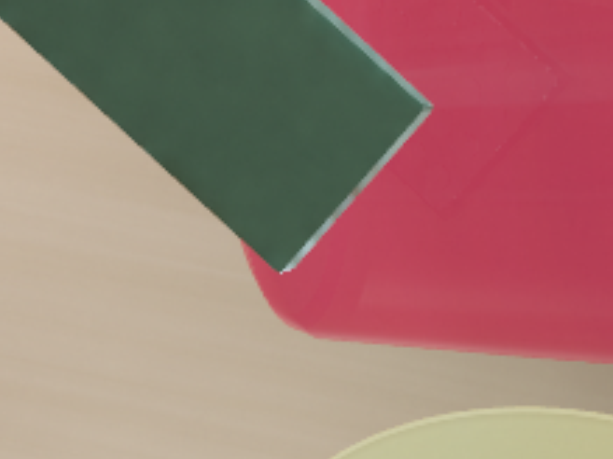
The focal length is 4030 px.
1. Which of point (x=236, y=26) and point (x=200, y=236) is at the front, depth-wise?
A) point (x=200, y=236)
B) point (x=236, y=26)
B) point (x=236, y=26)
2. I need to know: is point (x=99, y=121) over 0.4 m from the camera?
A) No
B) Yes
B) Yes
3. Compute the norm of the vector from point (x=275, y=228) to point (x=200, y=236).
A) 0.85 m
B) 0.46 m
B) 0.46 m
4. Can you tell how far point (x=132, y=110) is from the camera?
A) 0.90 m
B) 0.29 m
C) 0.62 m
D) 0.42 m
D) 0.42 m
